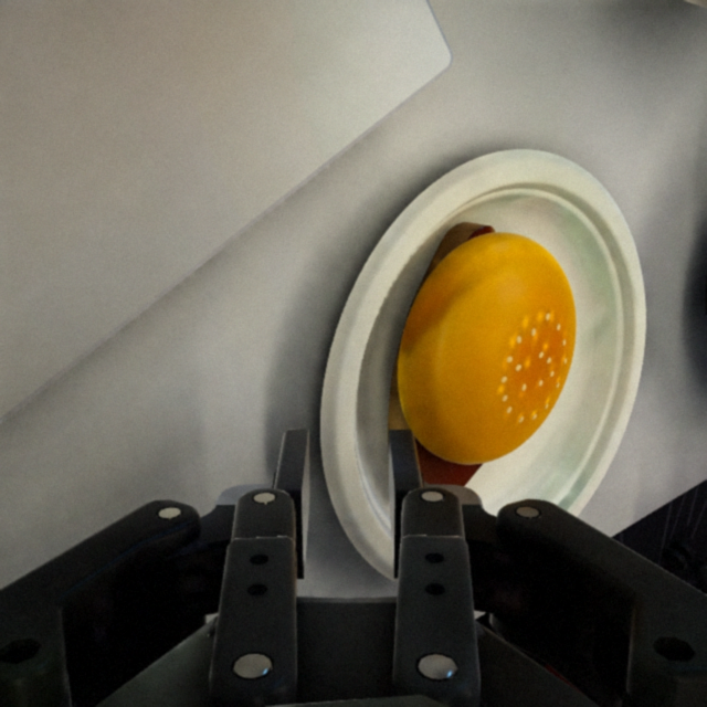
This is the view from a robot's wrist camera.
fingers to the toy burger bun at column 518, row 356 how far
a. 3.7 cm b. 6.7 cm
b. 6.7 cm
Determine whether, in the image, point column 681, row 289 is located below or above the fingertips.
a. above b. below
a. above
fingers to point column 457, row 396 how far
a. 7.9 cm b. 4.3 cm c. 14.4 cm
b. 4.3 cm
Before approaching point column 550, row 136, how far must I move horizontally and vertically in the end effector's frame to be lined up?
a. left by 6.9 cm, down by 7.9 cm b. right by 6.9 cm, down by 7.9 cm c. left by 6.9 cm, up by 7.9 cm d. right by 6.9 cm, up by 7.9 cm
d. right by 6.9 cm, up by 7.9 cm
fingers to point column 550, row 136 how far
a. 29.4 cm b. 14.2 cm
b. 14.2 cm
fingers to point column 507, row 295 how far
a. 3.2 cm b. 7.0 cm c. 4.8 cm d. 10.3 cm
b. 7.0 cm
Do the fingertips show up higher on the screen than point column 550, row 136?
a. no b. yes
a. no
